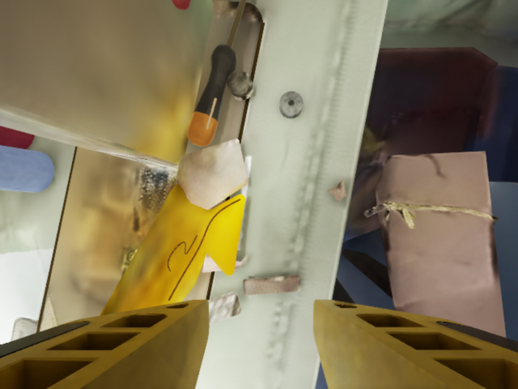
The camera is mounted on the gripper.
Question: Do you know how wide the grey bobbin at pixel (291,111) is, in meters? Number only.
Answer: 0.020

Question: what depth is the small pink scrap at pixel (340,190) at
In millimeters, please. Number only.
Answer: 173

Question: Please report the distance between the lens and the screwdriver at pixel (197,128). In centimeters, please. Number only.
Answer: 17.0

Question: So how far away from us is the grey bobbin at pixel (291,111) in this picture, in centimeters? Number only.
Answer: 17.7

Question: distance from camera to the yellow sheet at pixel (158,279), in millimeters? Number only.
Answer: 162

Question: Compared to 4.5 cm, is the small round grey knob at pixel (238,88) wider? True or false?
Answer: false

